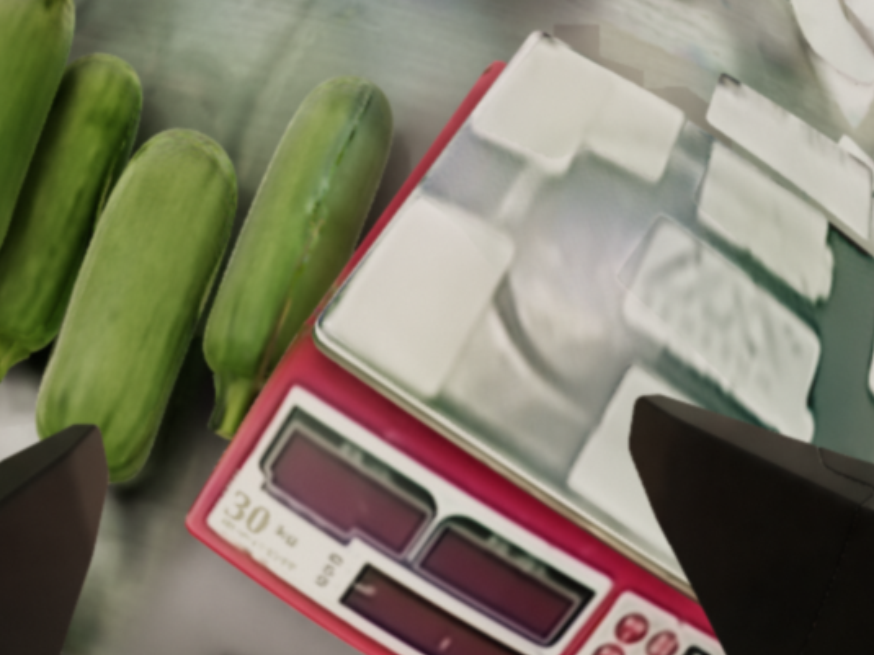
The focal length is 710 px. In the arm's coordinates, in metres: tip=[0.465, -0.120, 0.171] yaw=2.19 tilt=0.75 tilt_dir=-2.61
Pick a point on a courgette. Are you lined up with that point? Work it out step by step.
Courgette: pixel (138, 286)
Spot straight below the gripper: (316, 546)
Error right in the image: about -0.079 m
Error up in the image: about 0.118 m
Image right, in the arm's axes = (cos(yaw), sin(yaw)) = (cos(2.19), sin(2.19)) = (-0.580, 0.814)
Image up, in the arm's axes = (-sin(yaw), cos(yaw)) = (-0.814, -0.580)
Move = error right * image right + error up * image up = -0.079 * (-0.580, 0.814) + 0.118 * (-0.814, -0.580) = (-0.050, -0.133) m
Target = tip + move = (0.465, -0.120) + (-0.050, -0.133) = (0.415, -0.253) m
Distance to move = sqrt((-0.050)^2 + (-0.133)^2) = 0.142 m
Lined up (within 0.02 m)? 0.142 >= 0.02, so no
